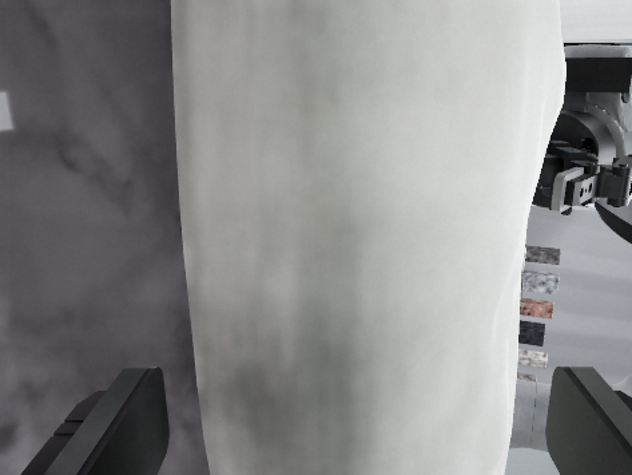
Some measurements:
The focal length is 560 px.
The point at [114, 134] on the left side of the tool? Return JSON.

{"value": true}

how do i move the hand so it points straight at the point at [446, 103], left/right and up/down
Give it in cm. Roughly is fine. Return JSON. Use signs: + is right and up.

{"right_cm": 2, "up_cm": 6}

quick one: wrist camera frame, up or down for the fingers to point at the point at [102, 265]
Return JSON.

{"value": "up"}

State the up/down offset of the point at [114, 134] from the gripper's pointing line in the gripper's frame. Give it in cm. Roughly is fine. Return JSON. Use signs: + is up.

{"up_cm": 5}

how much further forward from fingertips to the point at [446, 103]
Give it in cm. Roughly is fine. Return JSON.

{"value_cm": 1}

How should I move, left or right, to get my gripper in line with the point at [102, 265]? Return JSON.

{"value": "left"}

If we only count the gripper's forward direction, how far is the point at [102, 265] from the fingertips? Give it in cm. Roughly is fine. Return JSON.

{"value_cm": 2}

